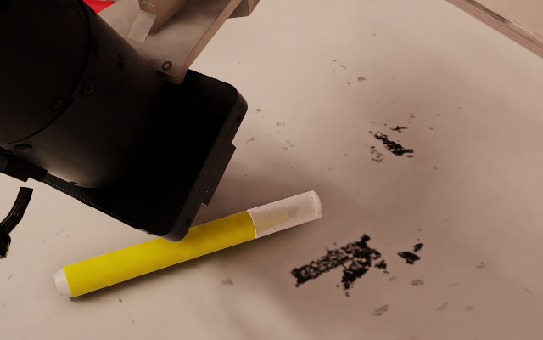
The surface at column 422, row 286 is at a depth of 30.2 centimetres.
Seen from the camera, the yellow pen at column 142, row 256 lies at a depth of 30.0 centimetres.
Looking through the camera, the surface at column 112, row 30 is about 21.9 centimetres away.
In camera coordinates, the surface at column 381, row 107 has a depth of 39.3 centimetres.
